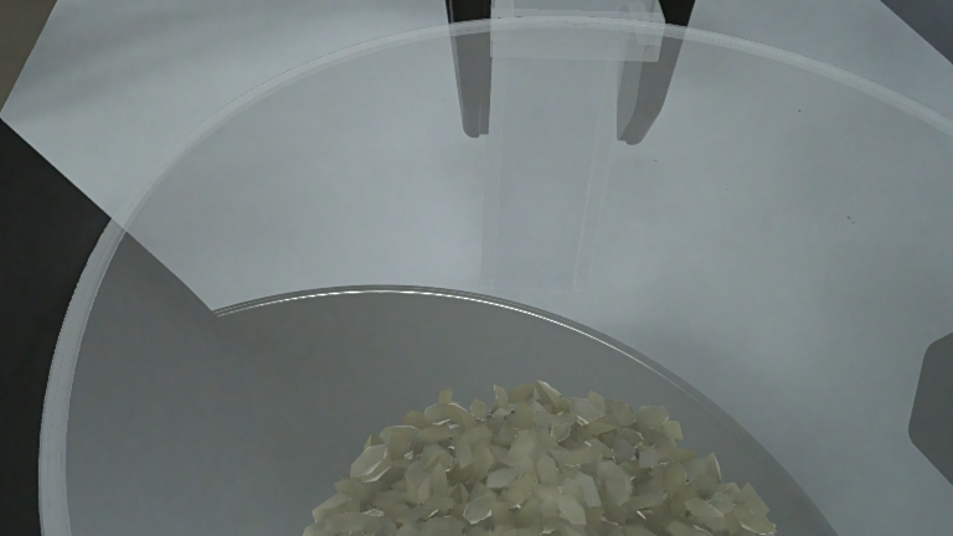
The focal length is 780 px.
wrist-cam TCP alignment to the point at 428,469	Left by 2cm, then down by 1cm
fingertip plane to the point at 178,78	40cm
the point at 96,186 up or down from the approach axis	Down
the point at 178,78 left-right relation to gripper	Left
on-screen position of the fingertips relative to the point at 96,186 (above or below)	Below
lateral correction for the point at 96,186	Left
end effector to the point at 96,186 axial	31cm
